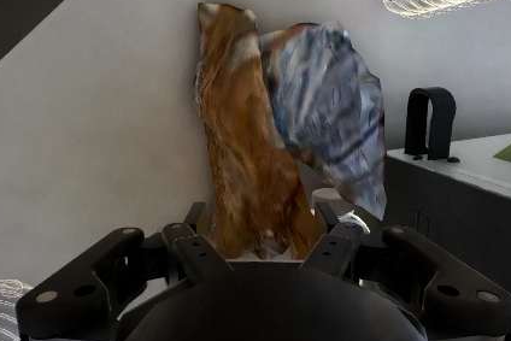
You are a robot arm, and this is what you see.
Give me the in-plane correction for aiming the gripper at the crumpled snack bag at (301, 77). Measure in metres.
0.022 m to the right; 0.077 m up

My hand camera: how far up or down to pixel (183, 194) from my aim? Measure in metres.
0.002 m up

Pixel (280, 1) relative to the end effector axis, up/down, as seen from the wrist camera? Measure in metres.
0.124 m up

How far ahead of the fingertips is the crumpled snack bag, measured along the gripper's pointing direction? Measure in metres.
0.007 m

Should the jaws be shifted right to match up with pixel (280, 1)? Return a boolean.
true

